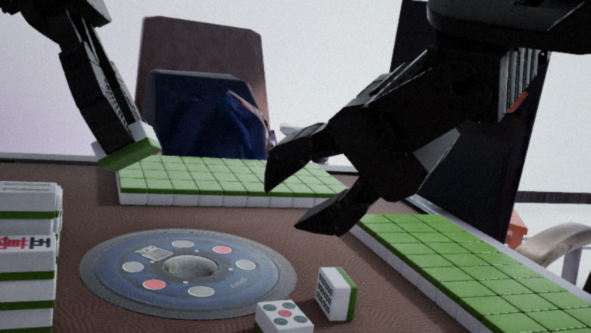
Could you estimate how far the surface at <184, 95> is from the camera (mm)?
1815 mm, roughly.
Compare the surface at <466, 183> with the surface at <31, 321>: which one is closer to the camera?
The surface at <31, 321> is nearer.
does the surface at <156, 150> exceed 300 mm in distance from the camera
yes
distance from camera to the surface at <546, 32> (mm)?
Estimated at 277 mm.
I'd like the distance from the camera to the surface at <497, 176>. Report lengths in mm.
Its depth is about 1541 mm.
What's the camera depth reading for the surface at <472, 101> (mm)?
319 mm, roughly.
